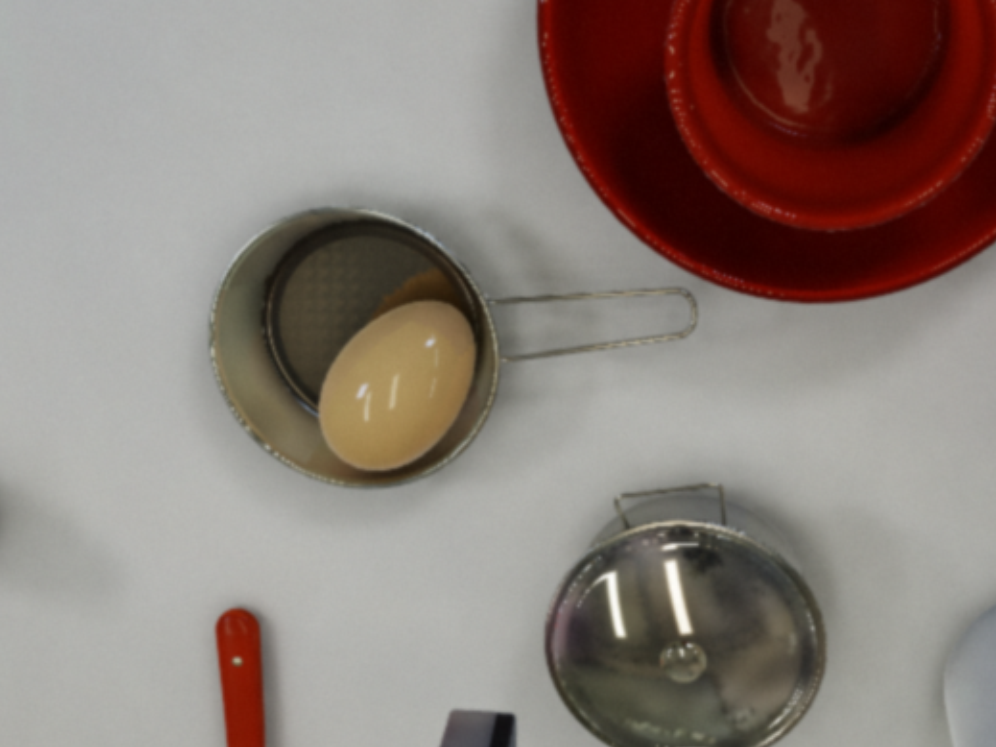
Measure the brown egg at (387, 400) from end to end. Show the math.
Real size ~ 6.4 cm
Opposite edges: (346, 462), (451, 305)
Size in pixels = sqrt((451 - 346)**2 + (462 - 305)**2) = 189 px
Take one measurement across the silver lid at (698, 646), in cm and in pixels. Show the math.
Real size ~ 9.1 cm
Opposite edges: (554, 646), (817, 646)
Size in pixels = 817 - 554 = 263 px
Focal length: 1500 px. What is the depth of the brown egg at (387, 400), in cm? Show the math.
Depth = focal length * real size / size in pixels = 1500 * 6.4 / 189 = 50.8 cm
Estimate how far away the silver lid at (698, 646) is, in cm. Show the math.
Depth = focal length * real size / size in pixels = 1500 * 9.1 / 263 = 51.9 cm
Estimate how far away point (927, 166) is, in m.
0.42
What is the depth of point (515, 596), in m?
0.57
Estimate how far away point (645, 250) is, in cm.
51.2
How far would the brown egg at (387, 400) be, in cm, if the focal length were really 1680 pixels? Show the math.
Depth = focal length * real size / size in pixels = 1680 * 6.4 / 189 = 56.9 cm
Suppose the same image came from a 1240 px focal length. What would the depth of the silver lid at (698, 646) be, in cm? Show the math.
Depth = focal length * real size / size in pixels = 1240 * 9.1 / 263 = 42.9 cm
